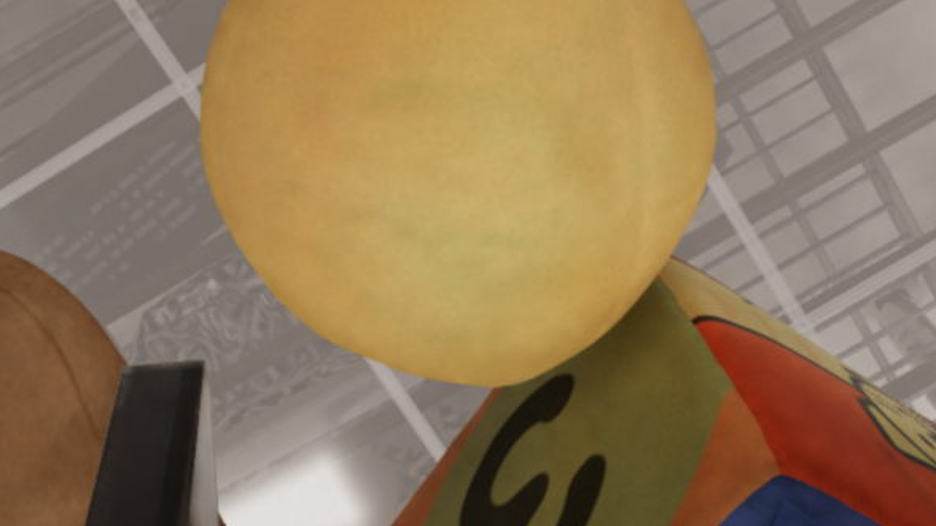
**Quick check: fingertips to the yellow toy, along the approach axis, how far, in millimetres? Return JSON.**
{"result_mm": 45}

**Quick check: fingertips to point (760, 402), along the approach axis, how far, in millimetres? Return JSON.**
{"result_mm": 43}

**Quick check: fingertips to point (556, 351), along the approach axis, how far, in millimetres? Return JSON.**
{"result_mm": 51}

